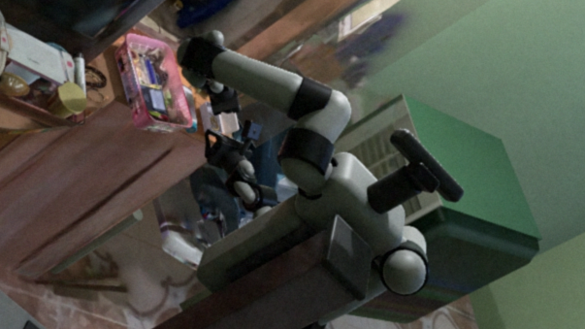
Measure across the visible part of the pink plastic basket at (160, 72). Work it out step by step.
Real size ≈ 24.2 cm
Opposite edges: (138, 35), (166, 132)
Size in the image = √((166 − 138)² + (132 − 35)²) = 101 px
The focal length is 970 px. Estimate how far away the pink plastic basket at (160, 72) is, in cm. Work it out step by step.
Distance from the camera = focal length × real size ÷ size in the image = 970 × 24.2 ÷ 101 = 232.4 cm
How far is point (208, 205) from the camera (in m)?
2.664
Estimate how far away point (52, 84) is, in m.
2.042
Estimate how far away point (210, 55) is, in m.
1.862
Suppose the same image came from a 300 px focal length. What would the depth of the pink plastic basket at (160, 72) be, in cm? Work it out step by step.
Distance from the camera = focal length × real size ÷ size in the image = 300 × 24.2 ÷ 101 = 71.9 cm
